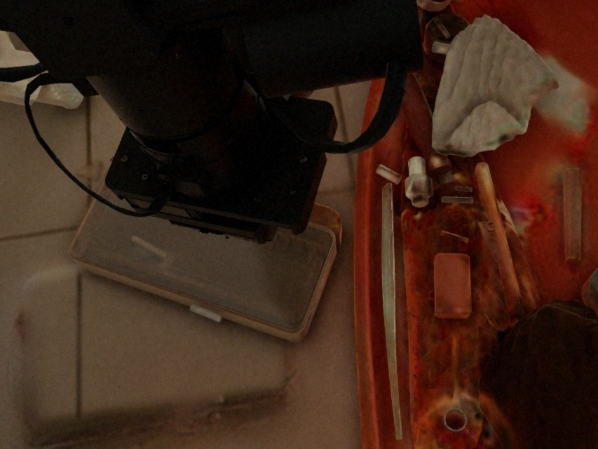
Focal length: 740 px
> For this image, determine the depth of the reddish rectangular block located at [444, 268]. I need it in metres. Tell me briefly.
0.481 m from the camera.
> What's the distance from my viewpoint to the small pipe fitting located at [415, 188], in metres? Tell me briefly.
Its depth is about 0.508 m.
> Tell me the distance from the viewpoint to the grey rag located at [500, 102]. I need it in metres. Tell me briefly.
Estimated at 0.518 m.
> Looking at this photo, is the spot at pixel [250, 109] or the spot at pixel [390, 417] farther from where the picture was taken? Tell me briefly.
The spot at pixel [390, 417] is more distant.
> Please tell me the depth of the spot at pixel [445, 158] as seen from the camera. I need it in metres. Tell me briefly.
I'd estimate 0.521 m.
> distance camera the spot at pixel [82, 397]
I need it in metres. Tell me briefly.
Close to 0.504 m.
